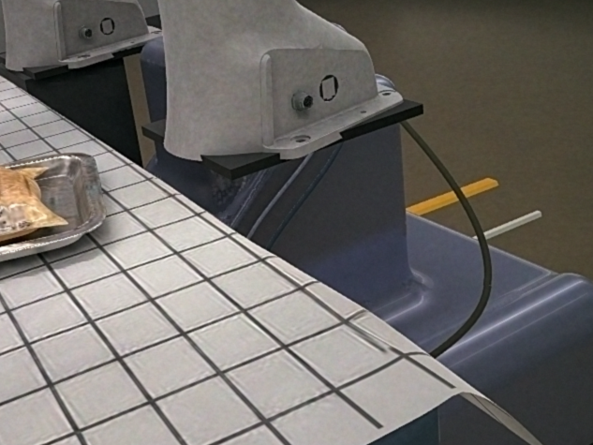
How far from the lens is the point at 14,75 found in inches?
43.58

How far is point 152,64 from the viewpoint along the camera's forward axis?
103.8 centimetres

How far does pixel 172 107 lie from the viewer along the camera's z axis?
2.391ft

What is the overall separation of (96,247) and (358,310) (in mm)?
205

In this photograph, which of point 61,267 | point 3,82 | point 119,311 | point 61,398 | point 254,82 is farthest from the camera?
point 3,82

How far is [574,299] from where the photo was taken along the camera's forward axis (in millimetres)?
1116

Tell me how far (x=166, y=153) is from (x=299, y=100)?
417mm

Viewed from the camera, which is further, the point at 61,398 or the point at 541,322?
the point at 541,322

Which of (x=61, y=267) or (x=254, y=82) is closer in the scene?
(x=61, y=267)

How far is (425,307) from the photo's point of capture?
3.767 ft

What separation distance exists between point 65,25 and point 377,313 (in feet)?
1.81

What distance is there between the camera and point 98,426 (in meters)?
0.41

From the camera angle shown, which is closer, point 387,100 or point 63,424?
point 63,424

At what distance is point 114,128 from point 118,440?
820 millimetres

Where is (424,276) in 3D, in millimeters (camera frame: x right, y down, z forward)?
(179, 75, 1221)

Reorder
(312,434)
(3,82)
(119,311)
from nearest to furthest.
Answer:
(312,434), (119,311), (3,82)

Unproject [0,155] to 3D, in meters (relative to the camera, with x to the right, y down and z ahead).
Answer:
(-0.283, -0.063, 0.794)

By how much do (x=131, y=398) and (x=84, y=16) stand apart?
78.8cm

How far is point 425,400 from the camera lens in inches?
15.91

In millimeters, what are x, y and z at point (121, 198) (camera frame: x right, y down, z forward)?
(-138, -19, 666)

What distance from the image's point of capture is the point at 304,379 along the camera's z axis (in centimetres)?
42.7

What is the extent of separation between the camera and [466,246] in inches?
50.91

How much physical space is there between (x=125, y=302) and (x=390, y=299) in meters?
0.67
